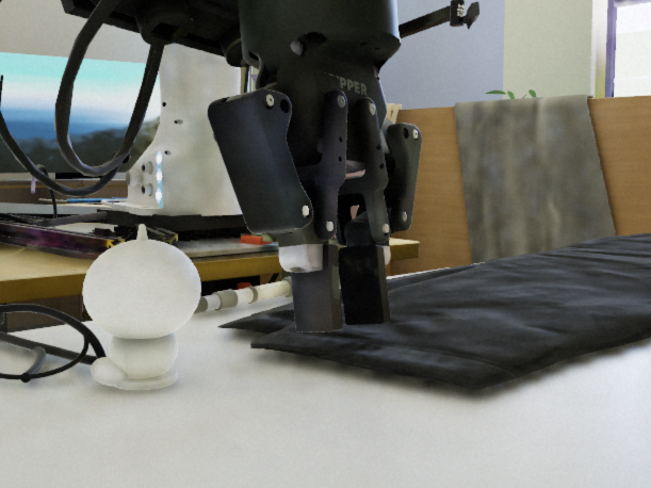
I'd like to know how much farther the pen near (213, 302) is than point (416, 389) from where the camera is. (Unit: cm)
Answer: 16.0 centimetres.
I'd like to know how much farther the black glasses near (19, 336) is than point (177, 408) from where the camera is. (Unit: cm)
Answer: 5.6 centimetres.
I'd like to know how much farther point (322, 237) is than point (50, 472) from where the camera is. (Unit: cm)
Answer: 9.6 centimetres.
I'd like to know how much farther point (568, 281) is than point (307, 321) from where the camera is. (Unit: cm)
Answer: 23.5 centimetres.
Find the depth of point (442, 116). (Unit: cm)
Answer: 180.5 centimetres.
